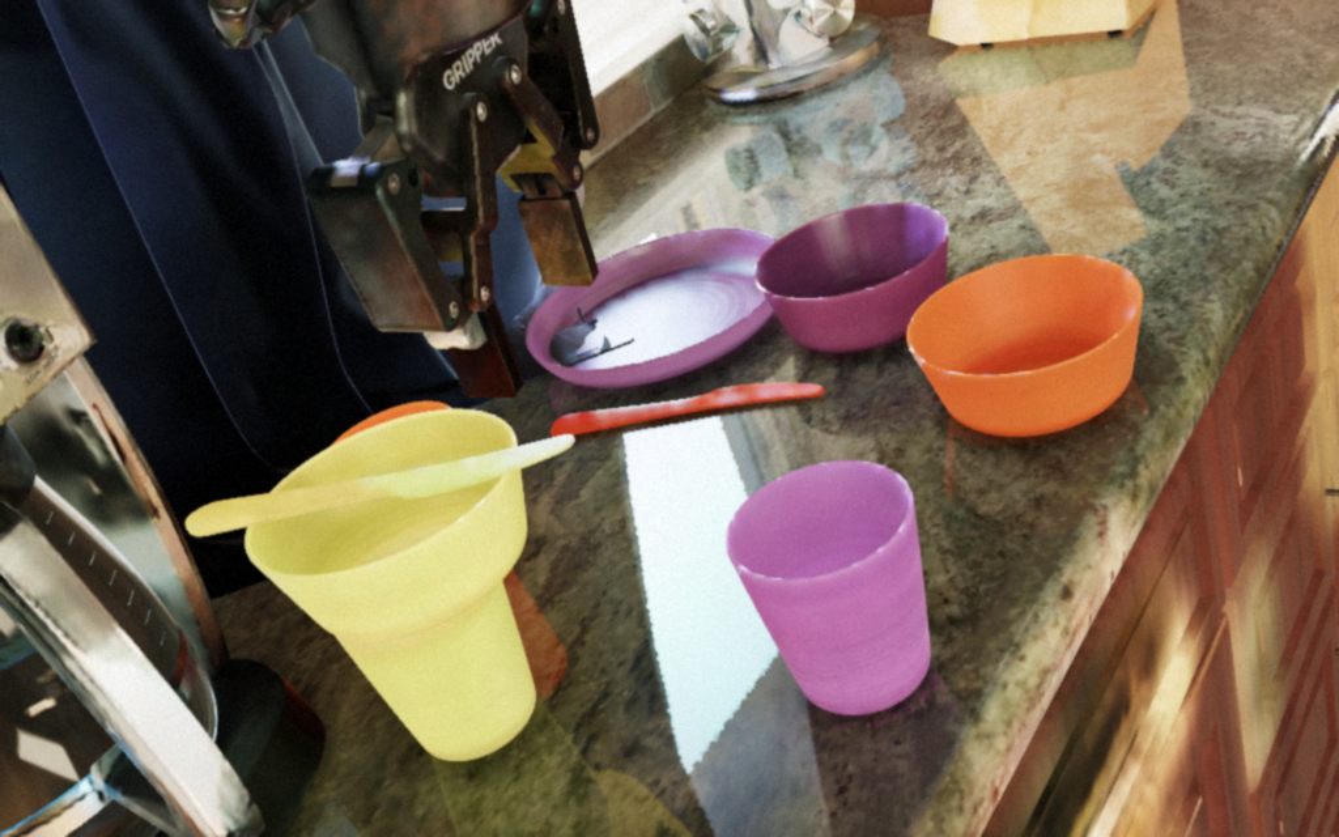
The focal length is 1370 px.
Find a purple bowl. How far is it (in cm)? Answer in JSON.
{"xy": [819, 271], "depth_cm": 88.3}
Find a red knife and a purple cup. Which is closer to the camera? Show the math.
Red knife: at (672, 408), depth ~ 81.8 cm
Purple cup: at (802, 535), depth ~ 58.6 cm
Depths: 58.6 < 81.8
Closer: purple cup
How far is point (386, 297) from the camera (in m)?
0.42
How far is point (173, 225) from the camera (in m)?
0.86
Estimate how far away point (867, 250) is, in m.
0.88
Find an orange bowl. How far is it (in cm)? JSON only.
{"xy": [1050, 351], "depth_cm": 74.7}
